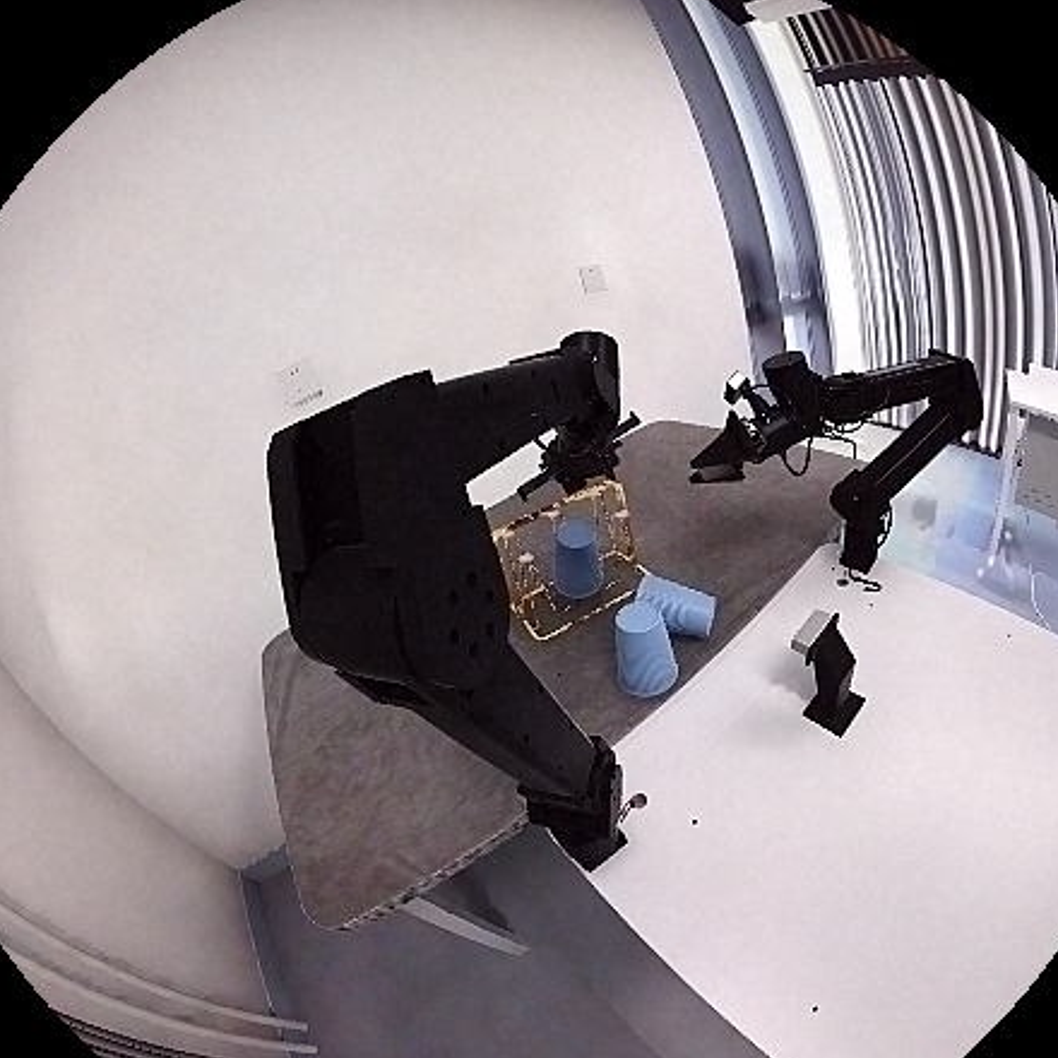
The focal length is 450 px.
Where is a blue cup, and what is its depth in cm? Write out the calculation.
Pixel: (638, 664)
Edges: (618, 651), (670, 647)
Size in pixels = √((670 - 618)² + (651 - 647)²) = 52 px
Actual size ≈ 6.6 cm
Distance from the camera = focal length × actual size / size in pixels = 450 × 6.6 / 52 = 57.1 cm
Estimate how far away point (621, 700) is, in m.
0.564
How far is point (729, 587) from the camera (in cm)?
67.1
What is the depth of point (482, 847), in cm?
44.7
